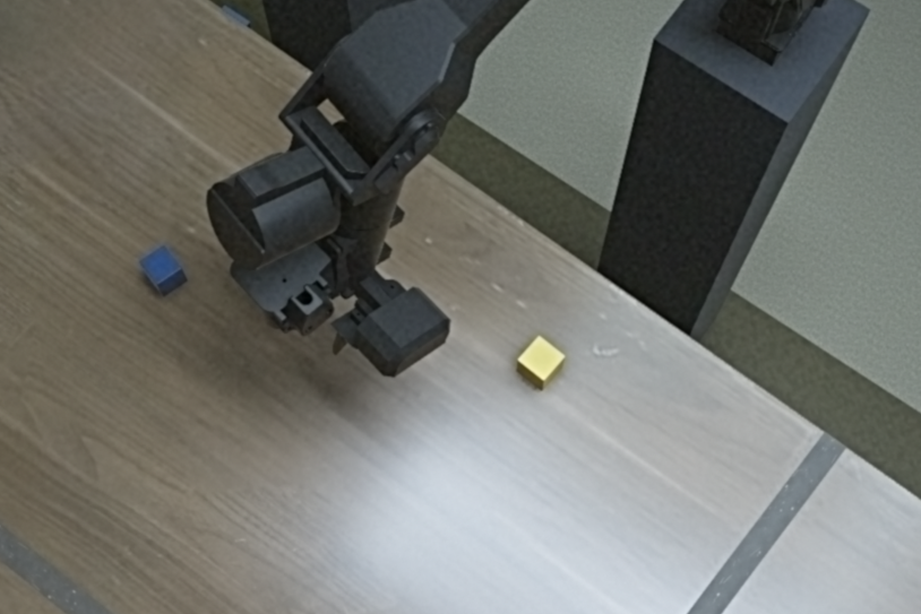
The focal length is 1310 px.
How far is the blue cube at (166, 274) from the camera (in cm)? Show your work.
True size ~ 3.5 cm
Edges: (151, 252), (176, 289)
Size in the image = sqrt((176 - 151)**2 + (289 - 252)**2) = 45 px
Distance = focal length * true size / size in the image = 1310 * 3.5 / 45 = 101.9 cm
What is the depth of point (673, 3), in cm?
201.3
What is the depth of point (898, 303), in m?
1.889
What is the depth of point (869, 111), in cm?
197.4
